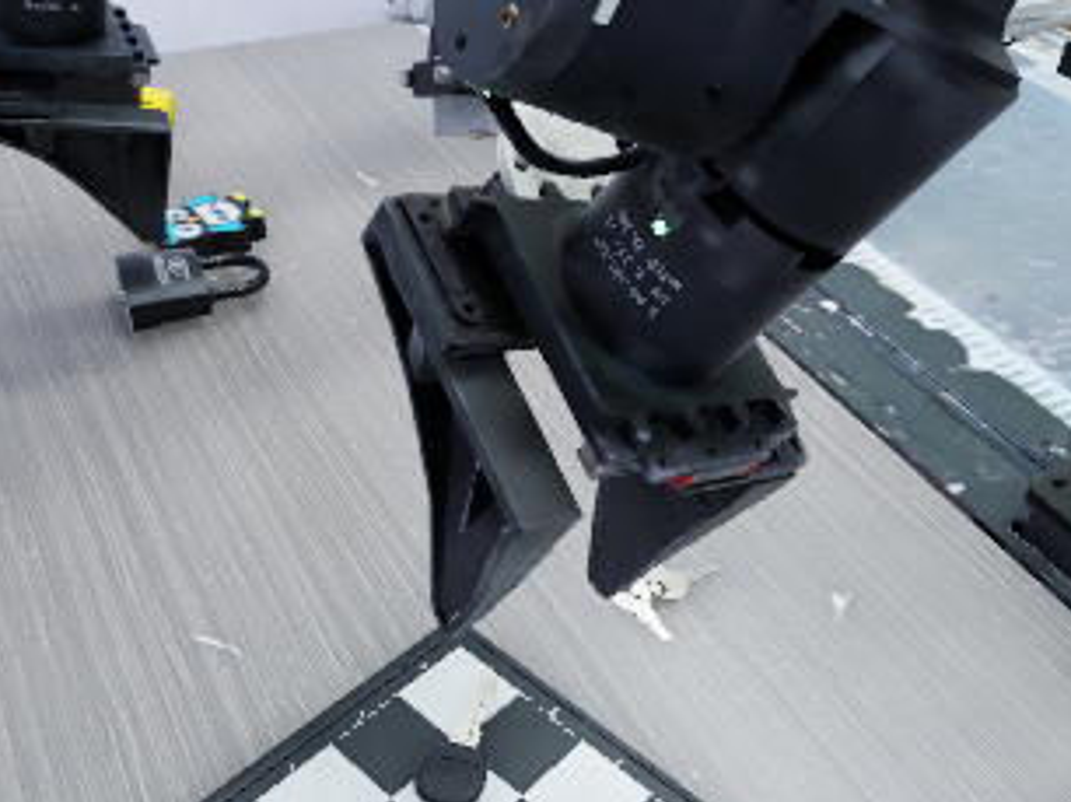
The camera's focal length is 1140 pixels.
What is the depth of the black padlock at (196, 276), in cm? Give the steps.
Actual span ≈ 8.9 cm
Edge pixels: (123, 295), (262, 260)
Span in pixels = √((262 − 123)² + (295 − 260)²) = 143 px
Depth = focal length × actual span / span in pixels = 1140 × 8.9 / 143 = 71.0 cm
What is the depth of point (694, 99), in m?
0.216
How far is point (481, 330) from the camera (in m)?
0.300
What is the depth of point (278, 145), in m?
0.873
